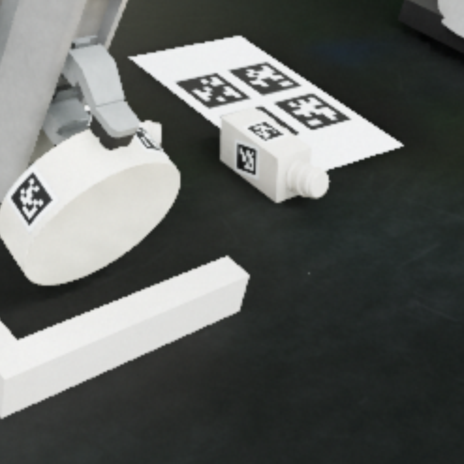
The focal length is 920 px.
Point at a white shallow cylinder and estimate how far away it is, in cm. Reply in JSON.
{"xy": [59, 194], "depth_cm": 45.1}
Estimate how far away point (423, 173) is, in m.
0.72
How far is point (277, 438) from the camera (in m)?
0.48
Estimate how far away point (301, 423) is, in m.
0.49
